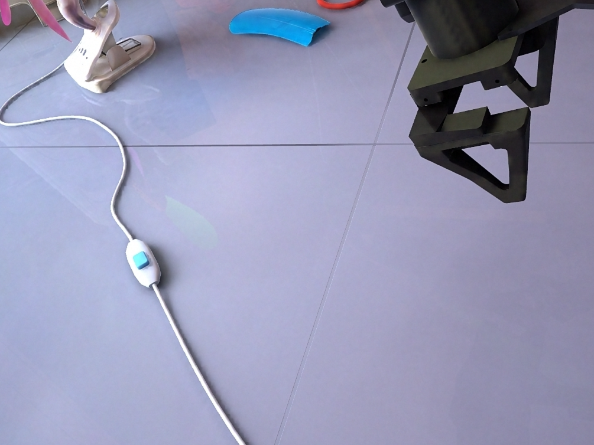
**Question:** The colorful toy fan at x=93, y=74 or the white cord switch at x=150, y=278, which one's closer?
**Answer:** The white cord switch.

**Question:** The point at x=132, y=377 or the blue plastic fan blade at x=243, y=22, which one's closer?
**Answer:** The point at x=132, y=377.

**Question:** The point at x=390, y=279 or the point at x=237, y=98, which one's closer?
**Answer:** The point at x=390, y=279.

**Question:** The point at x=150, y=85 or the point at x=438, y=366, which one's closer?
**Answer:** The point at x=438, y=366.

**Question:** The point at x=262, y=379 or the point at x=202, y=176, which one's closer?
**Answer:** The point at x=262, y=379.

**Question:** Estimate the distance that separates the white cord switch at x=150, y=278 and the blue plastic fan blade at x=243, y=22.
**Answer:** 18.9 inches.

